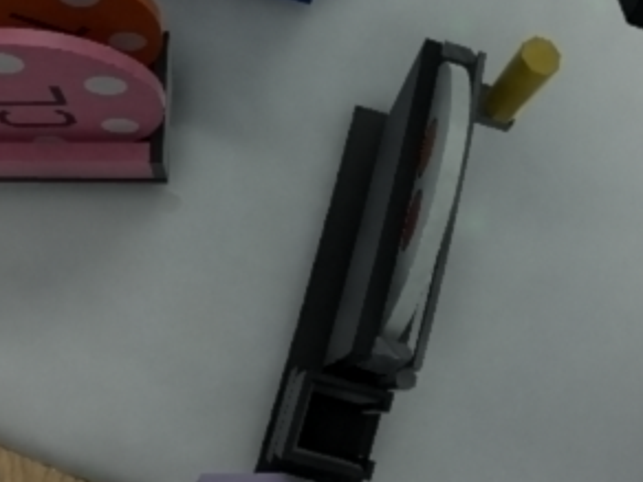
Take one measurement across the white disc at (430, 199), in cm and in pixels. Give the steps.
Physical span: about 8.9 cm
Edge pixels: (400, 336), (461, 66)
Apparent span = sqrt((461 - 400)^2 + (336 - 66)^2) = 277 px
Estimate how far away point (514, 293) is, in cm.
32.1
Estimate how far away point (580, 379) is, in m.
0.309
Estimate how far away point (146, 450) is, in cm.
30.0
